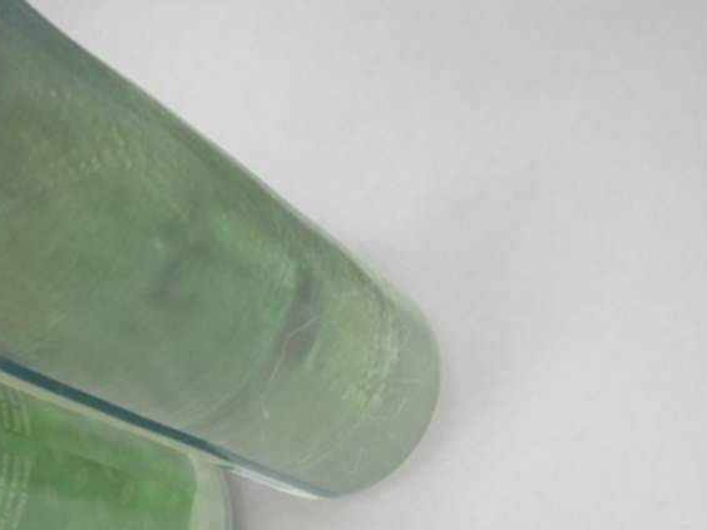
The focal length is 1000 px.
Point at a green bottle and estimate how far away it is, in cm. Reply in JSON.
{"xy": [114, 228], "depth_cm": 14.7}
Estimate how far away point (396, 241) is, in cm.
26.3
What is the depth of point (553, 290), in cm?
23.6
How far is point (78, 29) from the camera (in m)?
0.365
